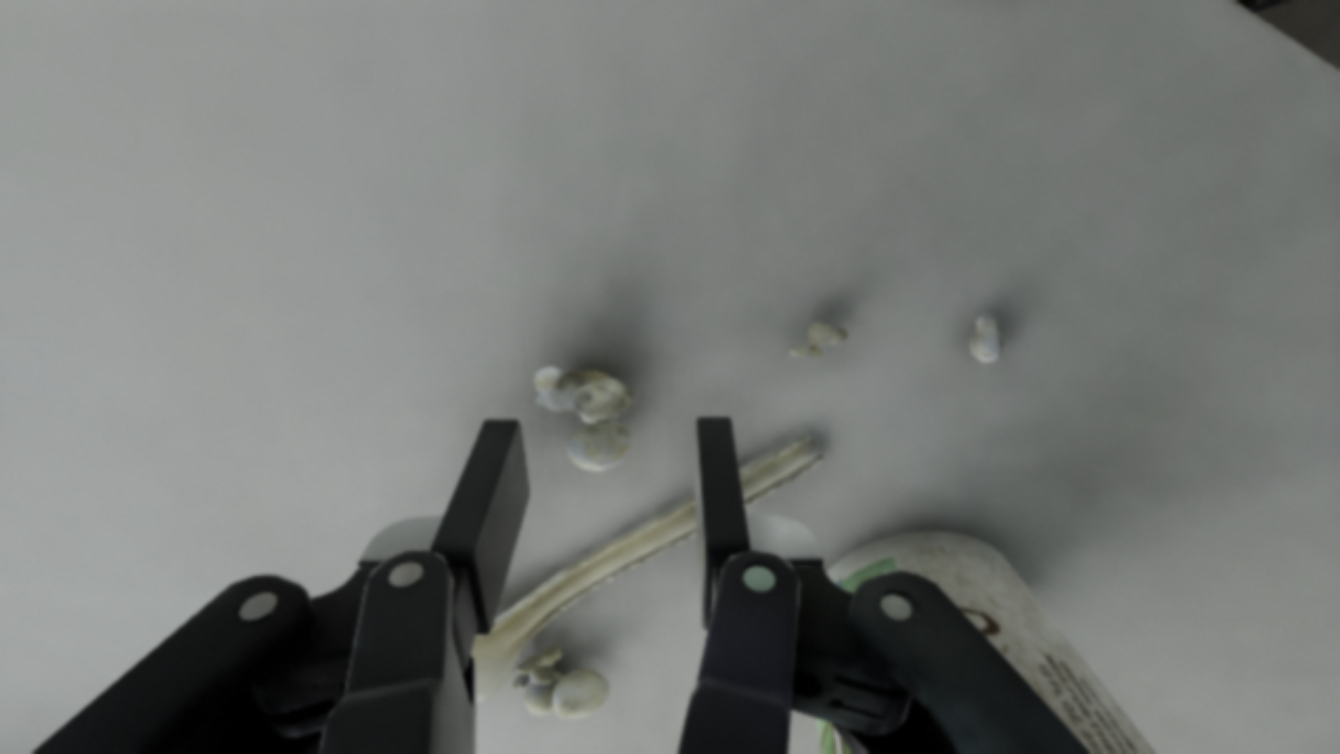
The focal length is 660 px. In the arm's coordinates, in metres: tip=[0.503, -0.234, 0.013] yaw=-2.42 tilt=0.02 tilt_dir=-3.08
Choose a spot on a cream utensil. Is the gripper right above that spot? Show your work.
Cream utensil: at (568, 585)
Where the gripper would land: (614, 424)
Error right in the picture ≈ -0.015 m
Error up in the picture ≈ -0.053 m
Picture right, in the arm's axes = (cos(yaw), sin(yaw)) = (cos(-2.42), sin(-2.42)) = (-0.751, -0.661)
Picture up, in the arm's axes = (-sin(yaw), cos(yaw)) = (0.661, -0.751)
Move = error right * picture right + error up * picture up = -0.015 * (-0.751, -0.661) + (-0.053) * (0.661, -0.751) = (-0.024, 0.050) m
Target = tip + move = (0.503, -0.234) + (-0.024, 0.050) = (0.479, -0.184) m
Length of the move = sqrt((-0.024)^2 + 0.050^2) = 0.055 m
Lined up (within 0.02 m)? 0.055 >= 0.02, so no
